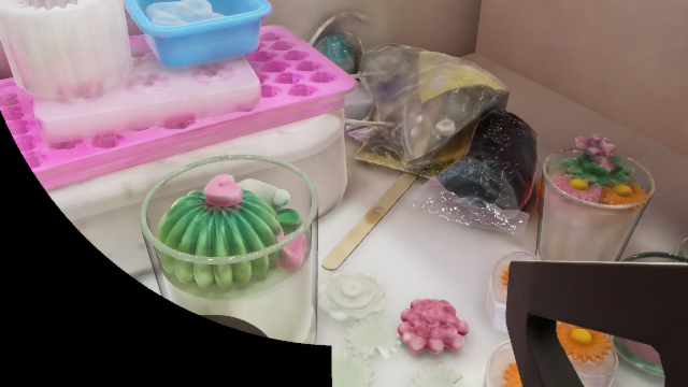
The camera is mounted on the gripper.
### From where the camera sits, does the spot at (151, 113) lie nearer than the clear plastic pouch at (449, 101)?
Yes

### distance the translucent rectangular silicone mold at (128, 102) and the glass candle cup at (575, 202)
(in inches)
9.4 in

### Could you estimate how far the translucent rectangular silicone mold at (128, 102) is from the camera (inches)?
13.3 in

### Which is at less depth: the spot at (382, 341) or the spot at (492, 92)?
The spot at (382, 341)

### Which is nearer to the camera, would you say: the spot at (560, 128) or the spot at (385, 339)?
The spot at (385, 339)

### Check: the spot at (168, 158) nearer than 7 in to camera?
No

### Not the pixel distance, the real one: how far is the clear plastic pouch at (449, 101) from the spot at (151, 113) (inches)?
8.2 in

